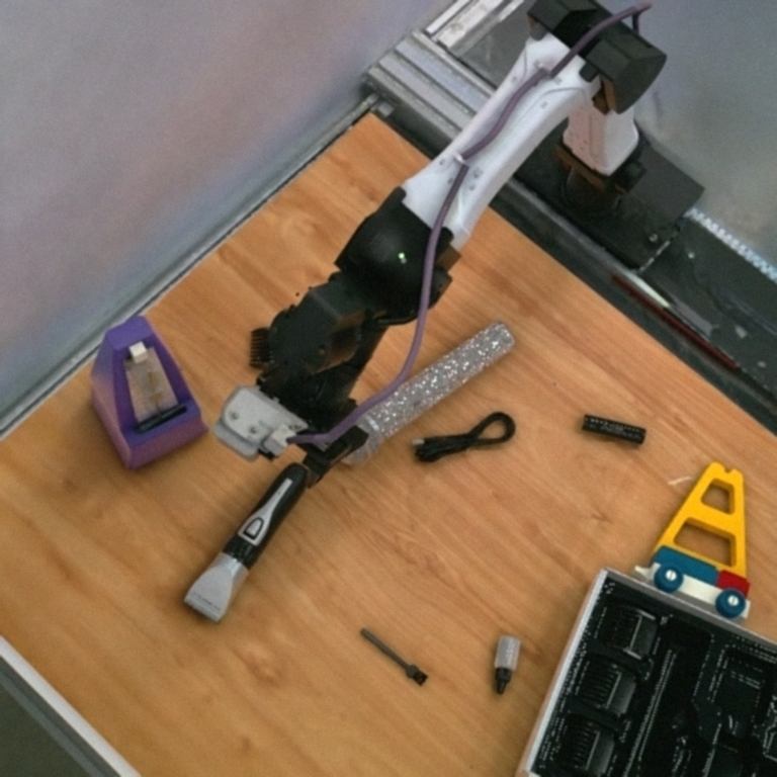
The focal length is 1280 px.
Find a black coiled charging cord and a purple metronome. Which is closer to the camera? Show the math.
Black coiled charging cord: pixel (470, 437), depth ~ 135.4 cm
Purple metronome: pixel (144, 384), depth ~ 121.4 cm
Depths: 121.4 < 135.4
Answer: purple metronome
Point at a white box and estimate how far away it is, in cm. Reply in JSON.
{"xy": [557, 684], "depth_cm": 120.2}
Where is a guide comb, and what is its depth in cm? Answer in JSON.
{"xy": [616, 696], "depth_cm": 121.7}
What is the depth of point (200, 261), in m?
1.43
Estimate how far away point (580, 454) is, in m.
1.36
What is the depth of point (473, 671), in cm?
126.4
